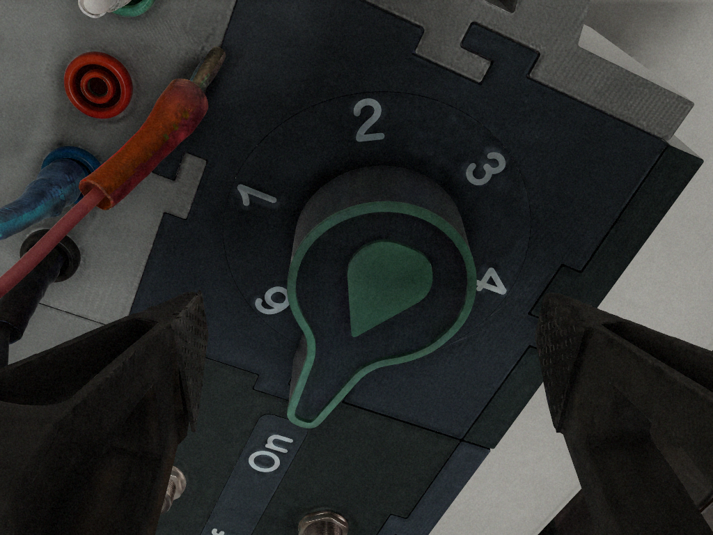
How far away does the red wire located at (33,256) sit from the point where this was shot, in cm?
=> That's 11.2 centimeters.
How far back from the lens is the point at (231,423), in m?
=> Close to 0.204 meters.
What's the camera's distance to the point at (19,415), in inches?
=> I'd say 3.4 inches.
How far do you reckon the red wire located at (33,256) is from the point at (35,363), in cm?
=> Looks like 1.9 centimeters.
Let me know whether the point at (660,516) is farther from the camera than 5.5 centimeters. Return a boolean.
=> true
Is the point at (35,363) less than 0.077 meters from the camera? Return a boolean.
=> false
